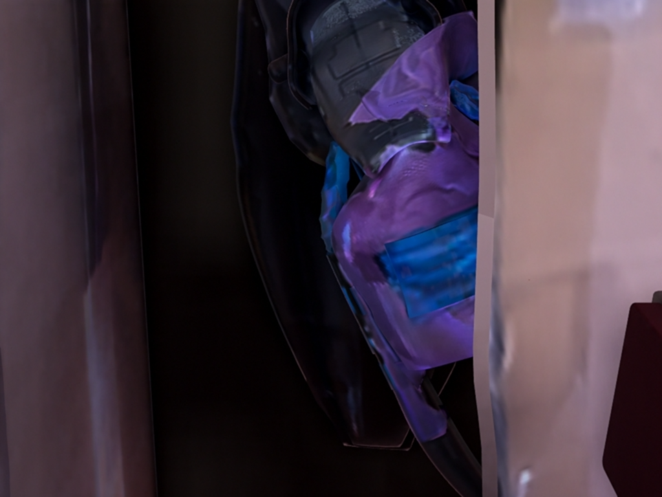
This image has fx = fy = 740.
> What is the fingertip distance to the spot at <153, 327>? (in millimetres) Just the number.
180
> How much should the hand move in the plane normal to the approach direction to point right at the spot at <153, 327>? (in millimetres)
left by 50, down by 79
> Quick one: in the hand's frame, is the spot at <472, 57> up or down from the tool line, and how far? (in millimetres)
up by 18
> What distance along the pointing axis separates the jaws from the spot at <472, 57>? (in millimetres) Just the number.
126
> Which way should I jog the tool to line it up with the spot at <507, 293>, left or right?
right
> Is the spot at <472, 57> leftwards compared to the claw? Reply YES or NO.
NO
